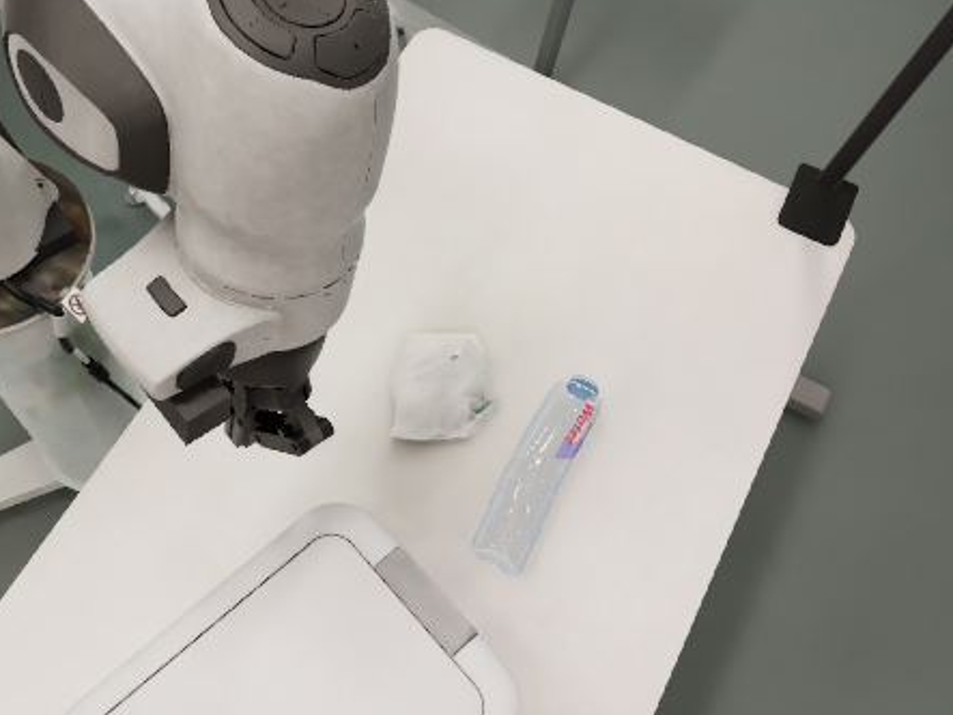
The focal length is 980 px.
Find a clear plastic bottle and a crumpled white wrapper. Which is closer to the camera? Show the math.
Clear plastic bottle: at (506, 554), depth ≈ 92.4 cm
Crumpled white wrapper: at (444, 384), depth ≈ 101.8 cm
Compare the depths: 92.4 < 101.8
Closer to the camera: clear plastic bottle
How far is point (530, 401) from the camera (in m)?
1.047
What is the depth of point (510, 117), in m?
1.203
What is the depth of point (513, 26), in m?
2.247
